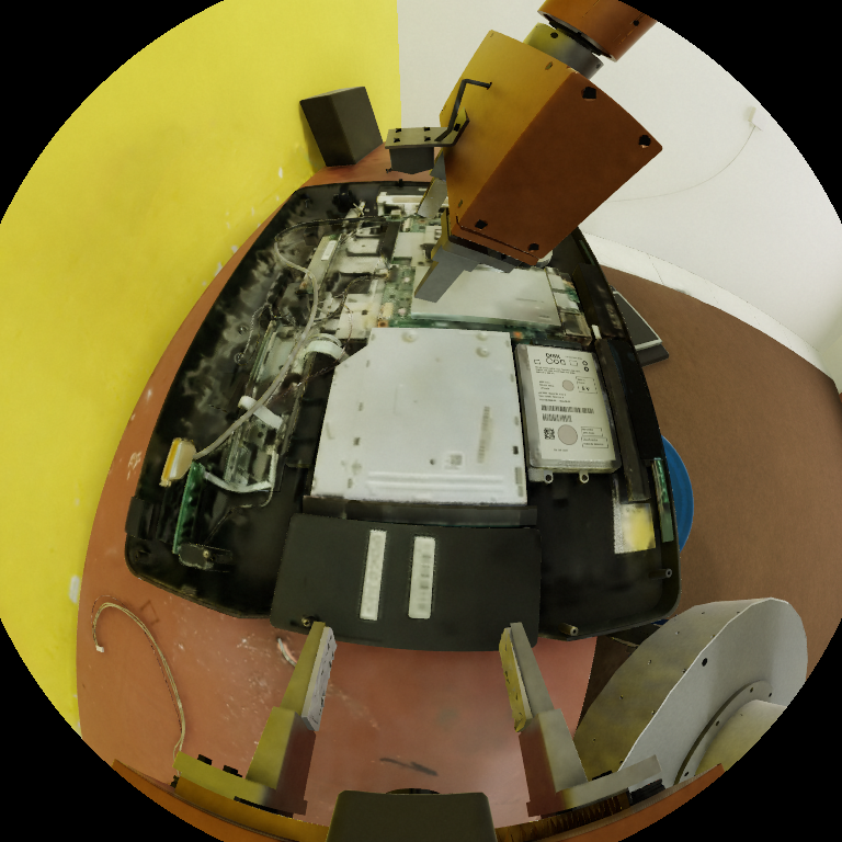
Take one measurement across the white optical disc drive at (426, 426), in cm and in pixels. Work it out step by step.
True size ≈ 12.8 cm
Opposite edges: (323, 423), (521, 429)
Size in the image = √((521 − 323)² + (429 − 423)²) = 198 px
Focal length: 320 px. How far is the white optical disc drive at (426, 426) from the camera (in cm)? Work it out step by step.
Depth = focal length × true size ÷ size in the image = 320 × 12.8 ÷ 198 = 20.7 cm
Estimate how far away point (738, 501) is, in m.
0.630
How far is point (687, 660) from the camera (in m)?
0.229
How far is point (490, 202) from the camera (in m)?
0.098
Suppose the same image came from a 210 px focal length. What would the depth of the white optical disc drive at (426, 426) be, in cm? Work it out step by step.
Depth = focal length × true size ÷ size in the image = 210 × 12.8 ÷ 198 = 13.6 cm
